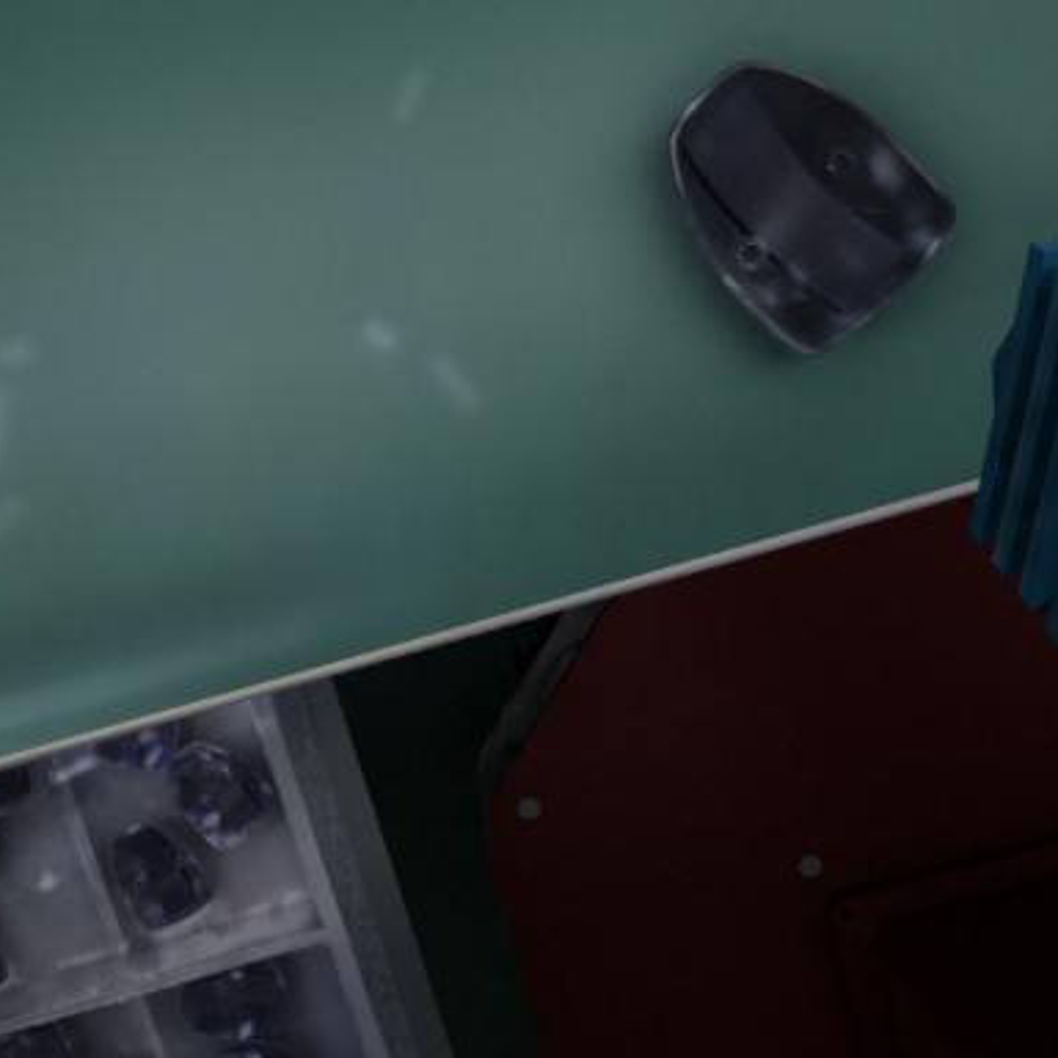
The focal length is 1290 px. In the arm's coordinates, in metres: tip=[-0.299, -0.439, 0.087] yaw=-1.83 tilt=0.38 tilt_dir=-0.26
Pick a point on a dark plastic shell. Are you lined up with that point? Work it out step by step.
Dark plastic shell: at (827, 221)
Where the gripper would land: (418, 375)
Gap right in the image ≈ 0.068 m
Gap up in the image ≈ 0.023 m
Image right, in the arm's axes = (cos(yaw), sin(yaw)) = (cos(-1.83), sin(-1.83)) = (-0.256, -0.967)
Image up, in the arm's axes = (-sin(yaw), cos(yaw)) = (0.967, -0.256)
Move = gap right × image right + gap up × image up = 0.068 × (-0.256, -0.967) + 0.023 × (0.967, -0.256) = (0.005, -0.072) m
Goal = tip + move = (-0.299, -0.439) + (0.005, -0.072) = (-0.294, -0.511) m
Length of the move = √(0.005² + (-0.072)²) = 0.072 m
Lined up (within 0.02 m)? 0.072 ≥ 0.02, so no
